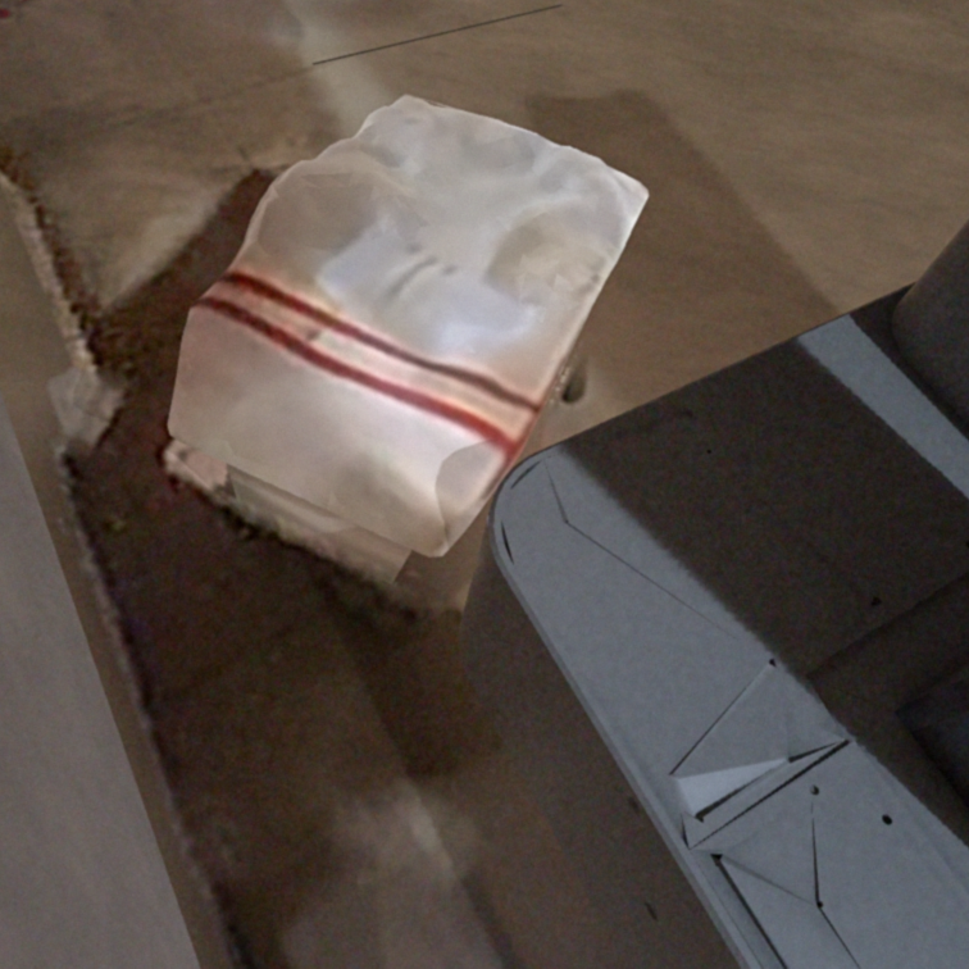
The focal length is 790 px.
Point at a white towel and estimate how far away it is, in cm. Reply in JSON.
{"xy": [432, 367], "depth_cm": 48.2}
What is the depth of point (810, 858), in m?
0.32
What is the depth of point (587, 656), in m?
0.36
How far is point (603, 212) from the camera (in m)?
0.53
